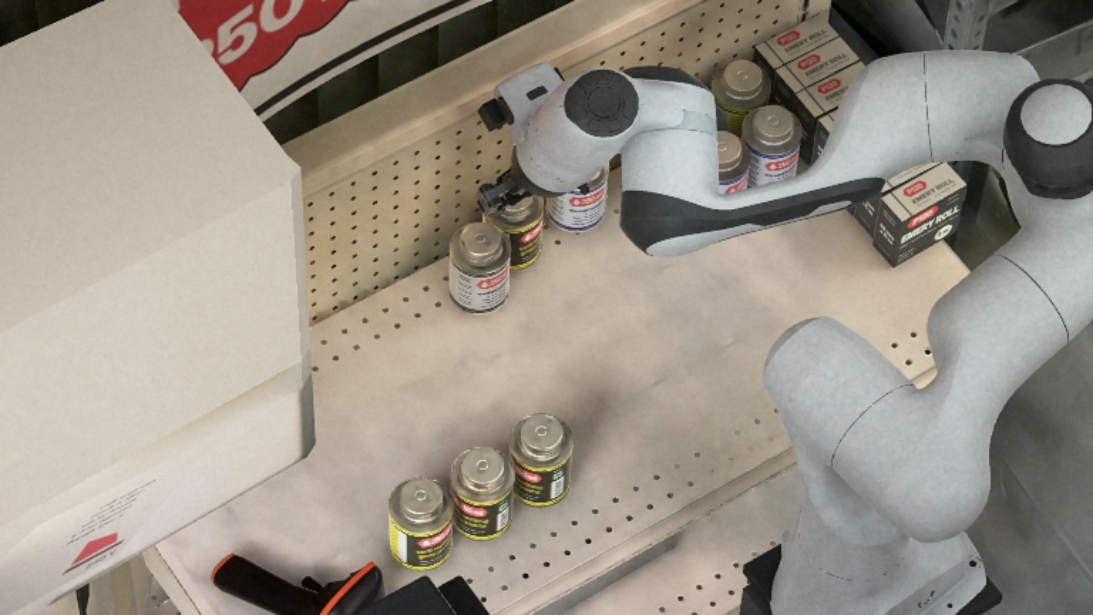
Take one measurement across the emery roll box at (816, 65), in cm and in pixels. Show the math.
True span ≈ 10.4 cm
Opposite edges: (769, 101), (845, 44)
Span in the image = √((845 - 769)² + (101 - 44)²) = 95 px
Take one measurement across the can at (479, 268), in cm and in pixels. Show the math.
True span ≈ 6.3 cm
Opposite edges: (449, 267), (509, 269)
Span in the image = √((509 - 449)² + (269 - 267)²) = 60 px
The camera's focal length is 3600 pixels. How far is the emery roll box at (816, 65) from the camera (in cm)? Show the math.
Depth = focal length · true span / span in the image = 3600 · 10.4 / 95 = 394.1 cm
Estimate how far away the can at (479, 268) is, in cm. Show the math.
Depth = focal length · true span / span in the image = 3600 · 6.3 / 60 = 378.0 cm
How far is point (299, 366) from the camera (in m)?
3.181
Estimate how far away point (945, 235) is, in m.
3.913
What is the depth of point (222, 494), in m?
3.268
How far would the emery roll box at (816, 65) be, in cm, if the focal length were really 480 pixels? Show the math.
Depth = focal length · true span / span in the image = 480 · 10.4 / 95 = 52.5 cm
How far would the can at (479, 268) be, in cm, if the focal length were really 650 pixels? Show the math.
Depth = focal length · true span / span in the image = 650 · 6.3 / 60 = 68.2 cm
